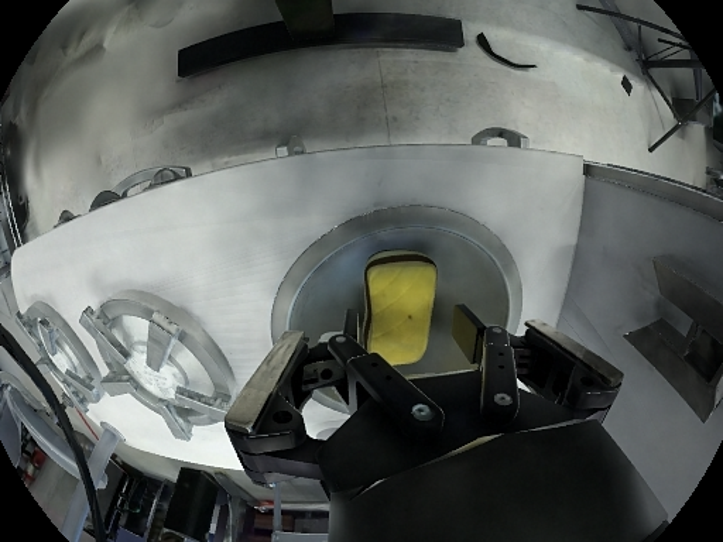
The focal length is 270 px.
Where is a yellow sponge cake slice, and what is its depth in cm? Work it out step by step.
Location: (393, 316)
Opposite edges: (364, 306), (431, 308)
Size in the image = √((431 - 364)² + (308 - 306)²) = 67 px
Real size ≈ 4.7 cm
Distance from the camera = focal length × real size / size in the image = 270 × 4.7 / 67 = 18.9 cm
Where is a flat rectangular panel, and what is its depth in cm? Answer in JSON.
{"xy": [655, 185], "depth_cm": 7.5}
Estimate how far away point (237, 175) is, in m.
0.120
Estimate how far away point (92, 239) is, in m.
0.123
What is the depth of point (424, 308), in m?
0.176
